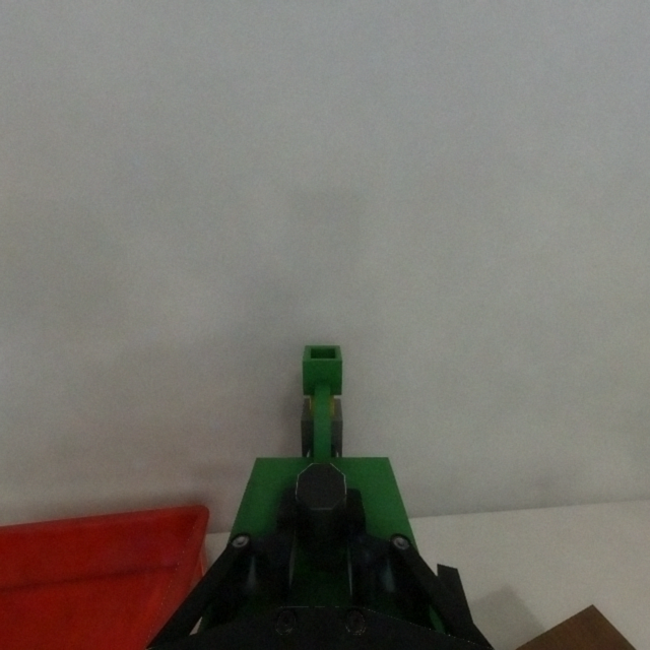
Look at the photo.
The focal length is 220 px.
Pixel [23, 304] appears at a camera distance of 18.4 cm.
Pixel [470, 181] appears at a camera distance of 18.1 cm.
Pixel [93, 435] appears at a camera distance of 22.2 cm.
Pixel [522, 159] appears at a camera distance of 17.9 cm.
